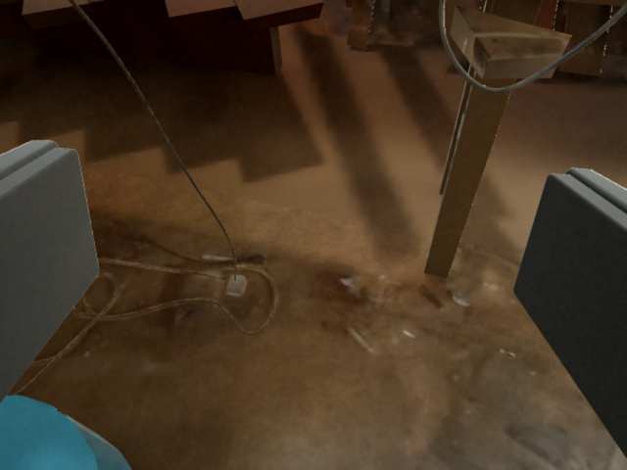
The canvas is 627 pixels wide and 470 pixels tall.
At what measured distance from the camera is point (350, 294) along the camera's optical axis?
4.505 ft

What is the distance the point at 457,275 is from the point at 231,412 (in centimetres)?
75.0

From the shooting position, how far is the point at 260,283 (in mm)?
1412

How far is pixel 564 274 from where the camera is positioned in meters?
0.066

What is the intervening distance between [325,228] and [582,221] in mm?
1466

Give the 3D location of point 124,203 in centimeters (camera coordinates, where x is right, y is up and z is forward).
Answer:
(-66.7, 11.3, 164.4)

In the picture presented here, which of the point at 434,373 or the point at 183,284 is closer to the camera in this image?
the point at 434,373

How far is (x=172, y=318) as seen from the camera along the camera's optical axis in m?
1.353

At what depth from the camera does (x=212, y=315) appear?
4.437 ft

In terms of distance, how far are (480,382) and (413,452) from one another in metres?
0.254

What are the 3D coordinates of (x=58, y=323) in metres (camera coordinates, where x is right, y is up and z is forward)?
(-0.037, -0.013, 0.067)

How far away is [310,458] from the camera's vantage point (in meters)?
1.105

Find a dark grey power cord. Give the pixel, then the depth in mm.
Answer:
(611, 20), 520 mm

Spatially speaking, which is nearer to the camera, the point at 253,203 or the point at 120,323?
the point at 120,323

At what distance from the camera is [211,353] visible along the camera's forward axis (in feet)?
4.200

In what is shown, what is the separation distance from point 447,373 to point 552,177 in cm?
124.2

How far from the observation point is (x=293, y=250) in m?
1.482
